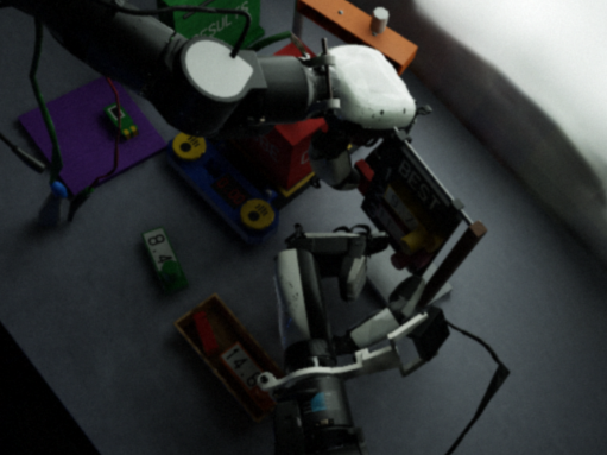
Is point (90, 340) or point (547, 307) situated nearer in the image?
point (90, 340)

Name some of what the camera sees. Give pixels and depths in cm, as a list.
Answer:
- timer (226, 196): 79.6 cm

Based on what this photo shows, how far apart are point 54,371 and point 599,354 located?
61.4 centimetres

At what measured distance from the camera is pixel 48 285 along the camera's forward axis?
751 mm

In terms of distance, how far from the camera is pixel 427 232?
2.137 ft

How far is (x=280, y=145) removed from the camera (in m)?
0.761

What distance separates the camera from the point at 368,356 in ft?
1.890

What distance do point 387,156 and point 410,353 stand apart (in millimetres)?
231

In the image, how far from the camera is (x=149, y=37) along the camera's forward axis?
52.5 centimetres

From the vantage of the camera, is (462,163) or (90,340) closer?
(90,340)

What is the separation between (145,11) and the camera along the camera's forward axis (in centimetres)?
50.6

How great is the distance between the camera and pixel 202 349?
2.399 ft

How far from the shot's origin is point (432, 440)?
71.2cm

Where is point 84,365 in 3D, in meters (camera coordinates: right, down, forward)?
(-0.227, 0.146, 0.716)

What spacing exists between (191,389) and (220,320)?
8.1cm

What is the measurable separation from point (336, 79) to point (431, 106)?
33.2 centimetres

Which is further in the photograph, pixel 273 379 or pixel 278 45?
pixel 278 45

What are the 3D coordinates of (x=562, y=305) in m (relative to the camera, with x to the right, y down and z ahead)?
(0.316, 0.096, 0.799)
